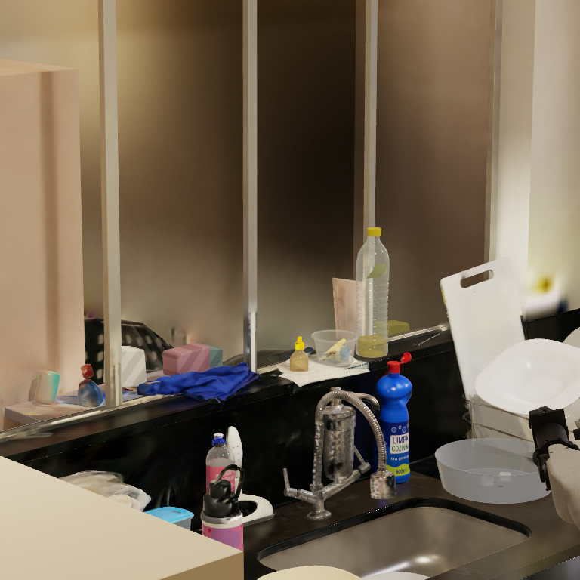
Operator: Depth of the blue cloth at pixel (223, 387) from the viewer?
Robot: 3.65 m
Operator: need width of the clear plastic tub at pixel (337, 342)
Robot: 0.08 m
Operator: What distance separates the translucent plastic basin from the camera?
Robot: 3.77 m
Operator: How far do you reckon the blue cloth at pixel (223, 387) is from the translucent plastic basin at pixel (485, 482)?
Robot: 0.59 m
